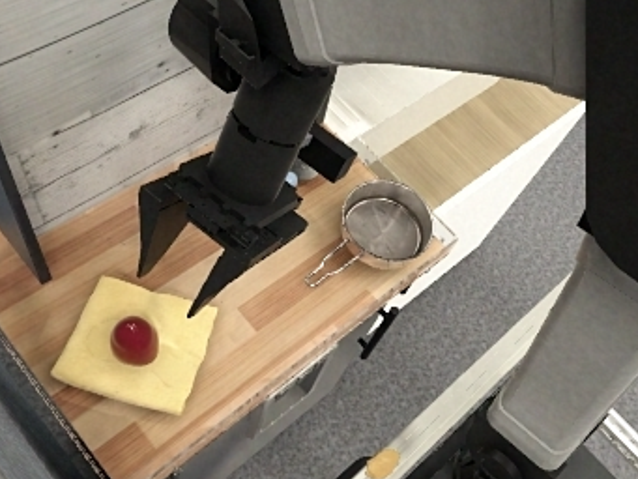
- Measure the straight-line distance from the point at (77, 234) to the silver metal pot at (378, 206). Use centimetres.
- 30.8cm
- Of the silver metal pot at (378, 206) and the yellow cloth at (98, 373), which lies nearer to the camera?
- the yellow cloth
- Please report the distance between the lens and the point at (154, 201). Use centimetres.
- 46.7cm
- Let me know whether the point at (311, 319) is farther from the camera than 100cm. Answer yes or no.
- no
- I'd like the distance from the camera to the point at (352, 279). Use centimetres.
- 63.5cm
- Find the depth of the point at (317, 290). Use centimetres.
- 62.1cm
